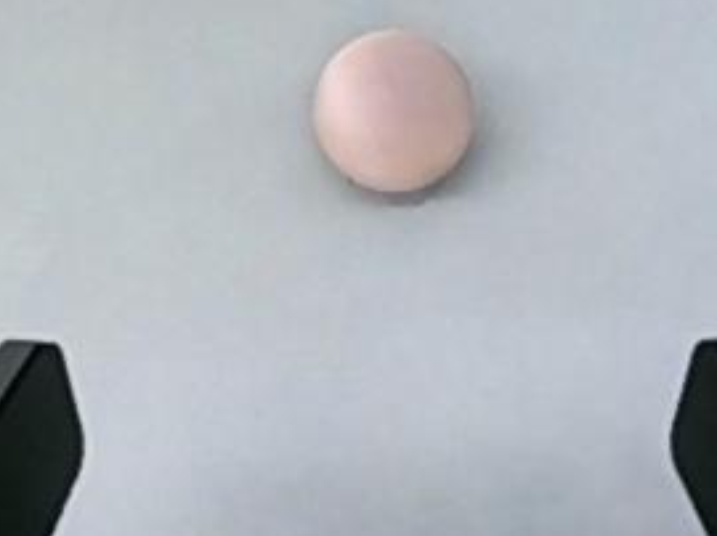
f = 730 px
The pale pink ball has a width of 2.3 in.
